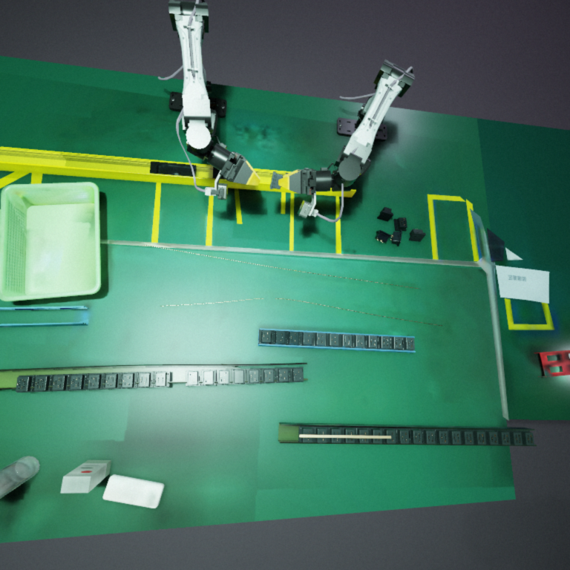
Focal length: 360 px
Camera-wise, the white power bank located at (133, 486) or the spot at (84, 210), which is closer?
A: the white power bank located at (133, 486)
B: the spot at (84, 210)
A
Camera-wise, the red rail located at (548, 373) or the black rail located at (204, 378), which is closer?
A: the black rail
B: the red rail
A
Camera-wise, the yellow rail track located at (12, 161) or the spot at (496, 263), which is closer?
A: the spot at (496, 263)
B: the yellow rail track located at (12, 161)
B
